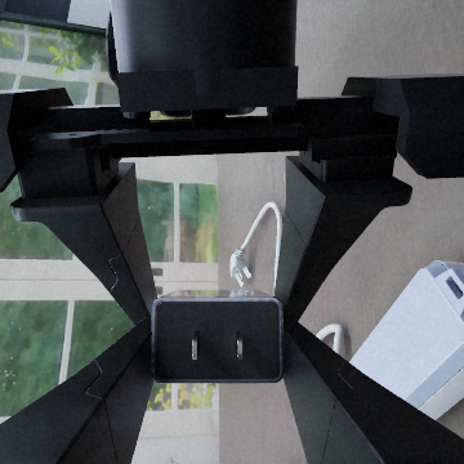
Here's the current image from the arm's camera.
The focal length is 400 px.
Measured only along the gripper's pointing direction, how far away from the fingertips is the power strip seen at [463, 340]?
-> 18 millimetres
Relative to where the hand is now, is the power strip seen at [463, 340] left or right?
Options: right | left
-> right
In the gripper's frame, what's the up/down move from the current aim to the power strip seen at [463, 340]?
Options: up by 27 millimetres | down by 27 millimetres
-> down by 27 millimetres
